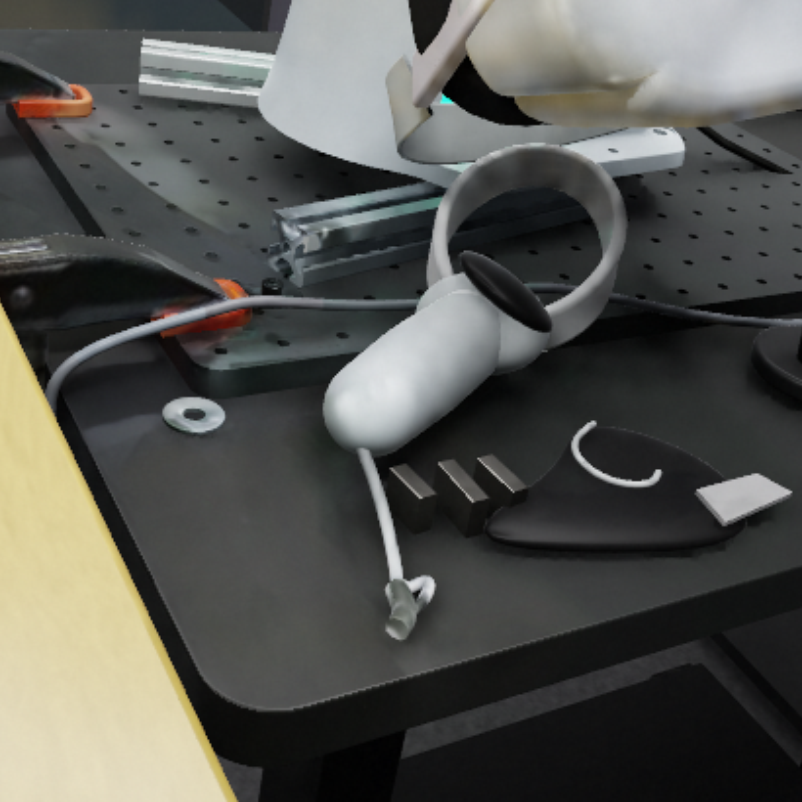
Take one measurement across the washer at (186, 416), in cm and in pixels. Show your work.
True span ≈ 2.2 cm
Endpoints: (162, 416), (224, 416)
Span in pixels = 224 - 162 = 62 px
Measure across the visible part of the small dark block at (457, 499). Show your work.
True span ≈ 2.4 cm
Endpoints: (453, 460), (461, 532)
Span in pixels = √((461 - 453)² + (532 - 460)²) = 72 px
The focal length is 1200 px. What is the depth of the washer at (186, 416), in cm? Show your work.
Depth = focal length · true span / span in pixels = 1200 · 2.2 / 62 = 42.6 cm
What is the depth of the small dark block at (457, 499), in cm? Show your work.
Depth = focal length · true span / span in pixels = 1200 · 2.4 / 72 = 40.0 cm
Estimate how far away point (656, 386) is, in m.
0.503
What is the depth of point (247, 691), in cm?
32.1
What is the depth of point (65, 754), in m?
0.217
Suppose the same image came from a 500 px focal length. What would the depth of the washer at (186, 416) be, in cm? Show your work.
Depth = focal length · true span / span in pixels = 500 · 2.2 / 62 = 17.7 cm
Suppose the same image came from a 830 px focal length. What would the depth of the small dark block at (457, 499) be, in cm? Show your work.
Depth = focal length · true span / span in pixels = 830 · 2.4 / 72 = 27.7 cm
